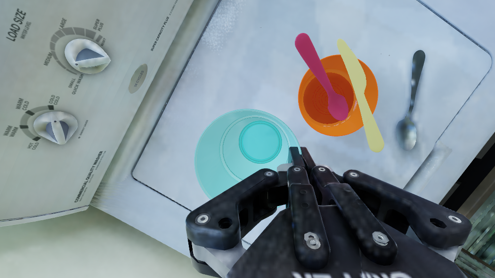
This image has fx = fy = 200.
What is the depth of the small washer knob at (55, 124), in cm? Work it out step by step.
True size ≈ 3.7 cm
Endpoints: (48, 139), (62, 112)
Size in the image = √((62 − 48)² + (139 − 112)²) = 30 px
Distance from the camera = focal length × true size / size in the image = 200 × 3.7 / 30 = 24.7 cm
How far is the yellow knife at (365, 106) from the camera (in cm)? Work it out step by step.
True size ≈ 16.7 cm
Endpoints: (345, 42), (380, 151)
Size in the image = √((380 − 345)² + (151 − 42)²) = 114 px
Distance from the camera = focal length × true size / size in the image = 200 × 16.7 / 114 = 29.3 cm
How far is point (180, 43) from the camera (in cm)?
32.1
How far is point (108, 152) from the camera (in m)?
0.321
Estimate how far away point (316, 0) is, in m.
0.318
